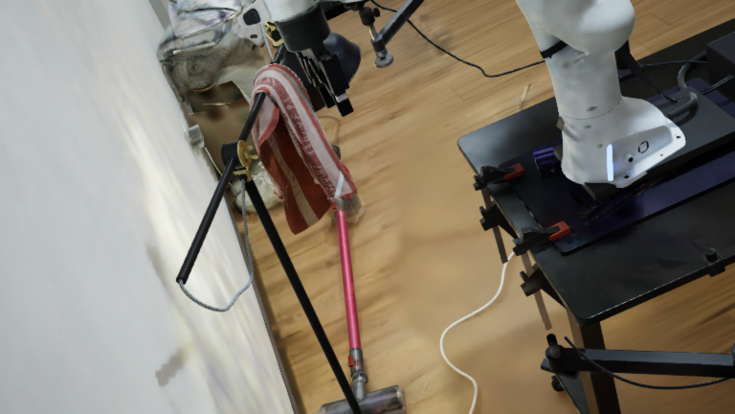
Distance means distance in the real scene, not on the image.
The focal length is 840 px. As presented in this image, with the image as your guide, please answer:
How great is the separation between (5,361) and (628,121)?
1109mm

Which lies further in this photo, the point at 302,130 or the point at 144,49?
the point at 144,49

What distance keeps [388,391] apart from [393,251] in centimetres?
65.0

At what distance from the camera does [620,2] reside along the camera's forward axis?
1.27m

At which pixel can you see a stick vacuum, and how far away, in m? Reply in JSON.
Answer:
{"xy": [394, 401], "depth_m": 2.410}

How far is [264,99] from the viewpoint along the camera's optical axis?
60.83 inches

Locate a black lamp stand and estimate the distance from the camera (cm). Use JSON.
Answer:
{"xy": [239, 151], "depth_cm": 137.6}

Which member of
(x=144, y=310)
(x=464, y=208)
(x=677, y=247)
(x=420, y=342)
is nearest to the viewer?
(x=144, y=310)

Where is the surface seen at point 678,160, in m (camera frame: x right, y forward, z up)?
(0.561, 1.520, 0.084)

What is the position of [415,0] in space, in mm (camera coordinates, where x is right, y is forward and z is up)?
(106, 1843, 451)

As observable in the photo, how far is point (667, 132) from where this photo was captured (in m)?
1.52

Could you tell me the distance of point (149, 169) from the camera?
1994 millimetres

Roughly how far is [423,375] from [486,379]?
0.20m

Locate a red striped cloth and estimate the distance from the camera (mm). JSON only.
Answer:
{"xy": [313, 191], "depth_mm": 1771}

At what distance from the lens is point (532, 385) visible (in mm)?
2358

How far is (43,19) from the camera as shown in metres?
1.61

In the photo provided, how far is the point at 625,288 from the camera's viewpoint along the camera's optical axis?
1.40 metres

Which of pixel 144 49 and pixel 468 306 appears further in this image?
pixel 144 49

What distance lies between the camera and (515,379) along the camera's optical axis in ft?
7.84

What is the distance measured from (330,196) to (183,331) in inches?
15.58
